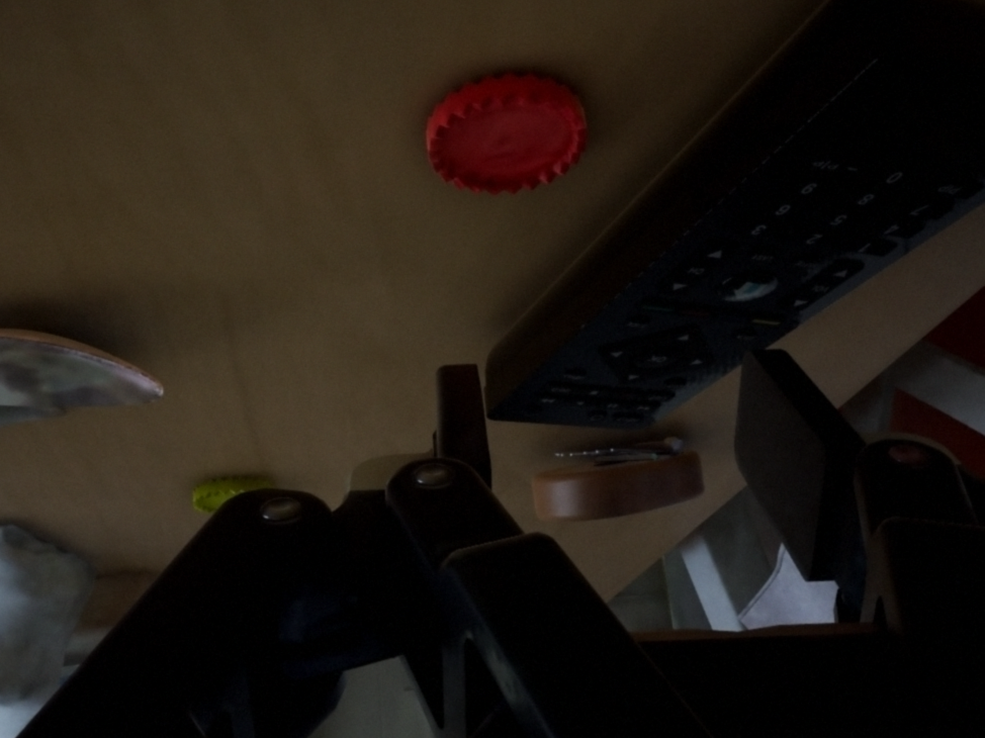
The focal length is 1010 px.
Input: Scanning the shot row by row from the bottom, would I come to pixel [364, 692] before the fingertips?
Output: Yes
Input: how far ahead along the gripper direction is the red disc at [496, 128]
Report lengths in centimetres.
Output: About 4.6 centimetres
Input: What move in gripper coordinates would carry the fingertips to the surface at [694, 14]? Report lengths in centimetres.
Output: Right 1.9 centimetres; up 6.0 centimetres; forward 3.5 centimetres
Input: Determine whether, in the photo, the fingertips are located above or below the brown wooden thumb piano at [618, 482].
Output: Above
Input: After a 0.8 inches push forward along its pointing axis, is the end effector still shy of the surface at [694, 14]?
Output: Yes
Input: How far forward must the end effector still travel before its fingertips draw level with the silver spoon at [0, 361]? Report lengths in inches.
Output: About 4.2 inches
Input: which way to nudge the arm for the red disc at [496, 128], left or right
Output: Left
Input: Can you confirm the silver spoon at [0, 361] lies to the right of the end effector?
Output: No
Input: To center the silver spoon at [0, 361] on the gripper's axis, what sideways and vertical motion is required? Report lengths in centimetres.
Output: Left 14.7 centimetres; down 3.5 centimetres
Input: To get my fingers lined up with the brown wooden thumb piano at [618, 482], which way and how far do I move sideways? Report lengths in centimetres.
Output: Right 3.7 centimetres
